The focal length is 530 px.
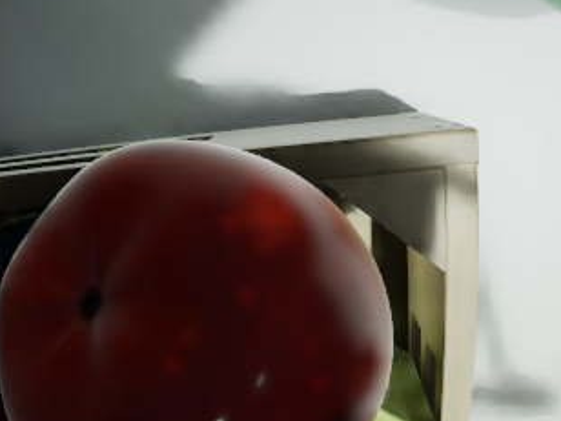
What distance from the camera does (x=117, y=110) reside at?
172 millimetres

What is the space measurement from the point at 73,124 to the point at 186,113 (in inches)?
1.60

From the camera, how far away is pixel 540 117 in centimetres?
16.9

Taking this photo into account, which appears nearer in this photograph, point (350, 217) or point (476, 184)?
point (476, 184)

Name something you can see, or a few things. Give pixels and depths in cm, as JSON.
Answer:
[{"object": "red apple", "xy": [122, 305], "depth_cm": 7.2}]

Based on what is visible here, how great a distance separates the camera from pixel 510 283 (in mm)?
185

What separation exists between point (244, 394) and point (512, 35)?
153 mm

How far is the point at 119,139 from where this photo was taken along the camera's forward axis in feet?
0.57

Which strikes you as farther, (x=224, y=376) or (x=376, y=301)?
(x=376, y=301)

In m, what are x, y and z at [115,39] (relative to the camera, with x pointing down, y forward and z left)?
(-0.057, 0.165, 0.055)

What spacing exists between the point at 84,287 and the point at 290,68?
0.11 meters

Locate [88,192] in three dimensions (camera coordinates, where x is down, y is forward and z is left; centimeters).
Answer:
(-0.3, 8.3, 3.1)

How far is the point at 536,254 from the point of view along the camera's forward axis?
0.597ft

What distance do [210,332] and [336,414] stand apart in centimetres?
2.3

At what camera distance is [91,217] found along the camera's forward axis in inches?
3.17

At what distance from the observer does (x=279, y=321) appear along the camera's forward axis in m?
0.07

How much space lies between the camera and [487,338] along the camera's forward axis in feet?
0.63

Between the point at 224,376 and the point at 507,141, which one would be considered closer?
the point at 224,376
